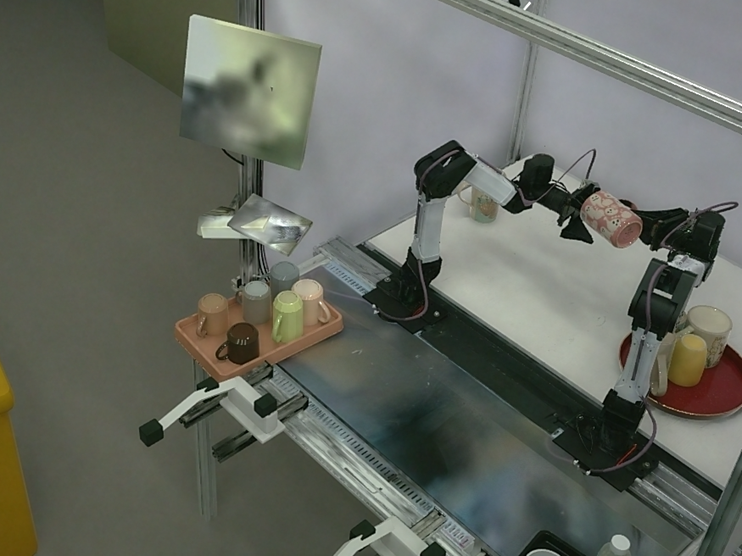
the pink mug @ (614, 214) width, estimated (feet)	0.5
